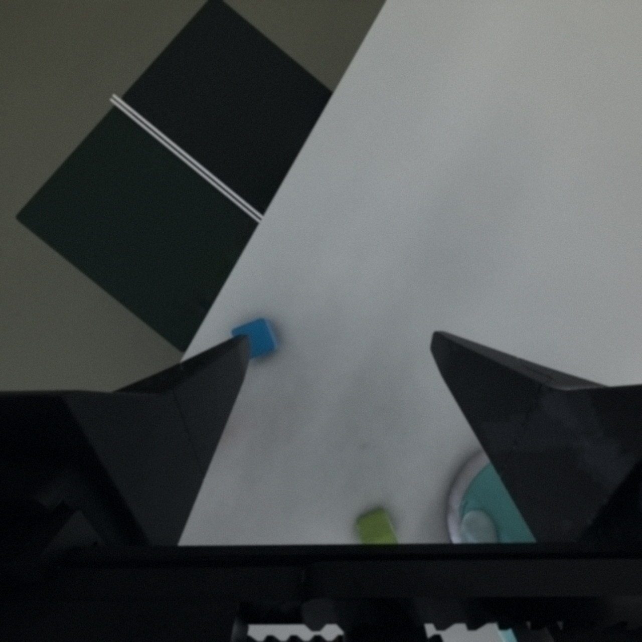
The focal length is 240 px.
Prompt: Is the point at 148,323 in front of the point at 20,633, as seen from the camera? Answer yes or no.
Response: No

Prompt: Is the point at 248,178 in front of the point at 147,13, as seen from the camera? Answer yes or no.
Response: Yes

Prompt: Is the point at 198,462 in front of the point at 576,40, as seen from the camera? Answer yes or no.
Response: Yes

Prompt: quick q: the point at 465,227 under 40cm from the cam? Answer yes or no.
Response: Yes

